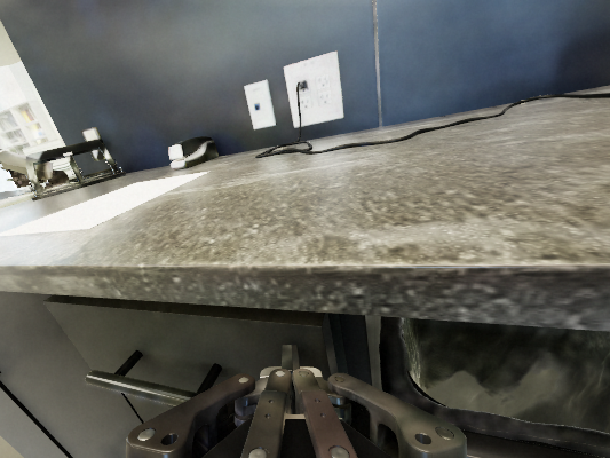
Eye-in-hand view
please estimate depth for the hole punch at (40, 191)
Report lengths in m. Just the number. 0.716
distance camera the white paper sheet at (87, 215)
Report lengths in m. Just the number. 0.362
What's the camera's distance to the black power cord at (592, 95), in m? Just the number. 0.451
what depth is pixel (402, 404) at
Report lengths in m. Just the number. 0.116
Check whether the distance from the camera to pixel (433, 17) exceeds 0.35 m. True or false? True
Assess if pixel (551, 426) is at a larger distance from the camera than pixel (525, 285). True or false? True
Find the distance between pixel (552, 76) and the camera. Report lengths in m. Just the number. 0.576
